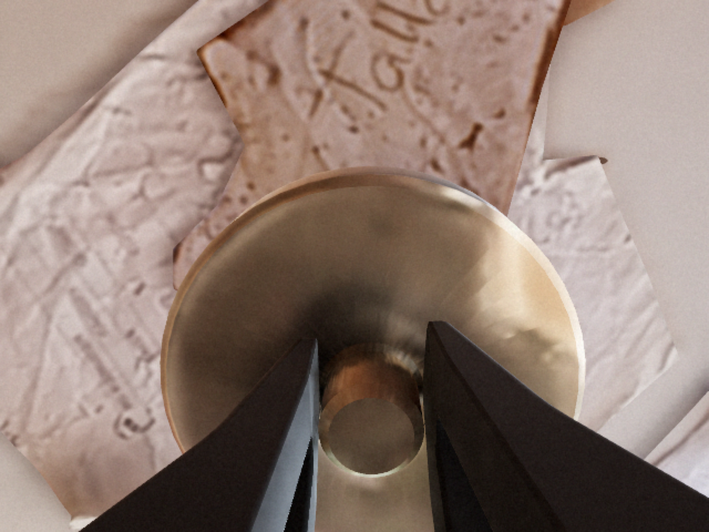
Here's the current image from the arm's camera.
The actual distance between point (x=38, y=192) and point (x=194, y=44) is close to 58 millimeters.
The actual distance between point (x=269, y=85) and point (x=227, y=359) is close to 81 millimeters.
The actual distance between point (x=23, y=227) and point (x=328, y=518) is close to 117 millimeters.
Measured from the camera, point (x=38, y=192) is 161 millimeters away.
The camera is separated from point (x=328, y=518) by 104 millimeters.
